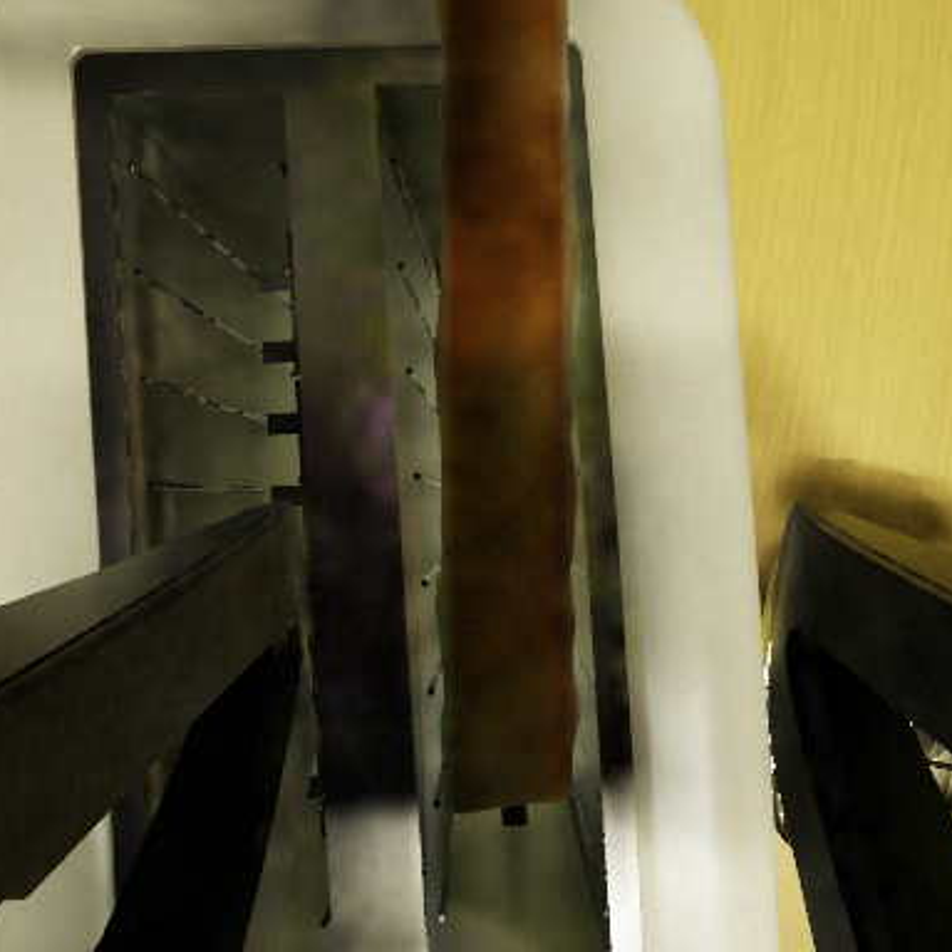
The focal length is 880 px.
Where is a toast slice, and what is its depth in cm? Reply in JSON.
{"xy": [511, 363], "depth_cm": 10.5}
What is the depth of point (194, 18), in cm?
13.8
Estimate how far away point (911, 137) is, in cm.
30.4
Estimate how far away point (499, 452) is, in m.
0.105
